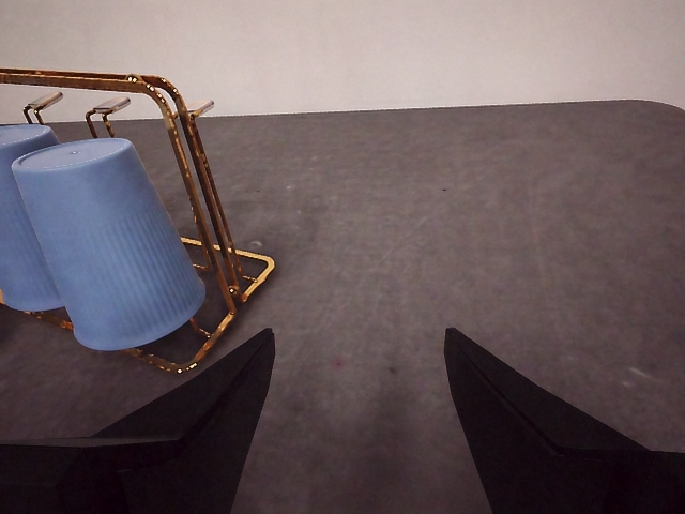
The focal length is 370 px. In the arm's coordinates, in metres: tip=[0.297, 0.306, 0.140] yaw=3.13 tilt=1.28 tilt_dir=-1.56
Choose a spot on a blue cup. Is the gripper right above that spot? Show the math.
Blue cup: pixel (112, 245)
Spot straight below the gripper: (370, 483)
Offset right in the picture ≈ -0.133 m
Offset up in the picture ≈ 0.076 m
Picture right, in the arm's axes = (cos(yaw), sin(yaw)) = (cos(3.13), sin(3.13)) = (-1.000, 0.012)
Picture up, in the arm's axes = (-sin(yaw), cos(yaw)) = (-0.012, -1.000)
Move = offset right * picture right + offset up * picture up = -0.133 * (-1.000, 0.012) + 0.076 * (-0.012, -1.000) = (0.132, -0.078) m
Goal = tip + move = (0.297, 0.306) + (0.132, -0.078) = (0.429, 0.228) m
Distance to move = sqrt(0.132^2 + (-0.078)^2) = 0.153 m
Lined up (within 0.02 m)? 0.153 >= 0.02, so no
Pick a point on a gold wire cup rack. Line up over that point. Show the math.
Gold wire cup rack: pixel (193, 140)
Spot straight below the gripper: (370, 483)
Offset right in the picture ≈ -0.098 m
Offset up in the picture ≈ 0.134 m
Picture right, in the arm's axes = (cos(yaw), sin(yaw)) = (cos(3.13), sin(3.13)) = (-1.000, 0.012)
Picture up, in the arm's axes = (-sin(yaw), cos(yaw)) = (-0.012, -1.000)
Move = offset right * picture right + offset up * picture up = -0.098 * (-1.000, 0.012) + 0.134 * (-0.012, -1.000) = (0.096, -0.135) m
Goal = tip + move = (0.297, 0.306) + (0.096, -0.135) = (0.393, 0.171) m
Distance to move = sqrt(0.096^2 + (-0.135)^2) = 0.166 m
Lined up to begin with (within 0.02 m)? 0.166 >= 0.02, so no
